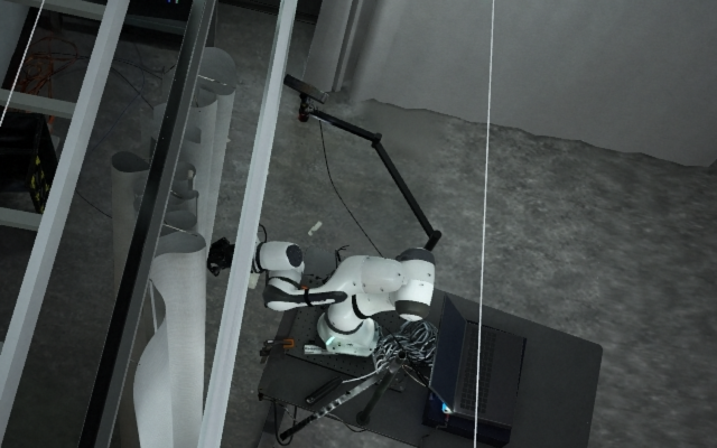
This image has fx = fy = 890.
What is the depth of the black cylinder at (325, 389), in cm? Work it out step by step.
Real span ≈ 15.6 cm
Edges: (306, 404), (341, 377)
Span in the image = √((341 - 306)² + (404 - 377)²) = 44 px
Distance from the camera = focal length × real span / span in the image = 890 × 15.6 / 44 = 315.5 cm
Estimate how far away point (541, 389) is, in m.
3.29
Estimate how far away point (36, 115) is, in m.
3.76
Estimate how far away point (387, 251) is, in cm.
452.2
